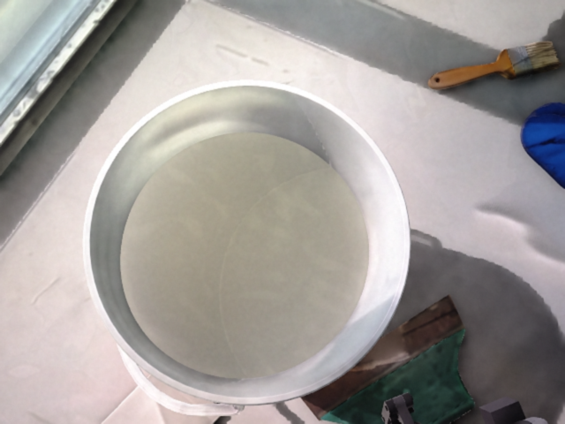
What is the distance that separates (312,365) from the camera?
483mm

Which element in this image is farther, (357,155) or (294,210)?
(294,210)

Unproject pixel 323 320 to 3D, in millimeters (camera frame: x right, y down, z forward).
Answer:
(37, 98, 526)

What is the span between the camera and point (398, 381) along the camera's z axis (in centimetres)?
68.3

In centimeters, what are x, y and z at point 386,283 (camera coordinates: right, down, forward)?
(8.4, 5.9, 47.1)

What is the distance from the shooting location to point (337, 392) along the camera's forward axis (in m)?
0.679

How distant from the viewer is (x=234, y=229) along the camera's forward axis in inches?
21.00

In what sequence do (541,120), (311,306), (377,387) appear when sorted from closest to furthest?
(311,306) < (377,387) < (541,120)

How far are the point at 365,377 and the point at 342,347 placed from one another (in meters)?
0.233

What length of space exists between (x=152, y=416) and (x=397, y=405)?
284 millimetres

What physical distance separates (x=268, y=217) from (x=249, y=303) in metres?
0.081

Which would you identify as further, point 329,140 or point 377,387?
point 377,387

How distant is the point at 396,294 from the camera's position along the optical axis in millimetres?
439

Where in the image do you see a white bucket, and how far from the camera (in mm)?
(205, 281), 521 mm

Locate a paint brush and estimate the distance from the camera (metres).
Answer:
[539, 56], 0.775 metres

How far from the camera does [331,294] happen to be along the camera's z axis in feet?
1.742

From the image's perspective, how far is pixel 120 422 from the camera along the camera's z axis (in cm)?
64.7

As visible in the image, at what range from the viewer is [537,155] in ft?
2.446

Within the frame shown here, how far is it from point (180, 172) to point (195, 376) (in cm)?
18.5
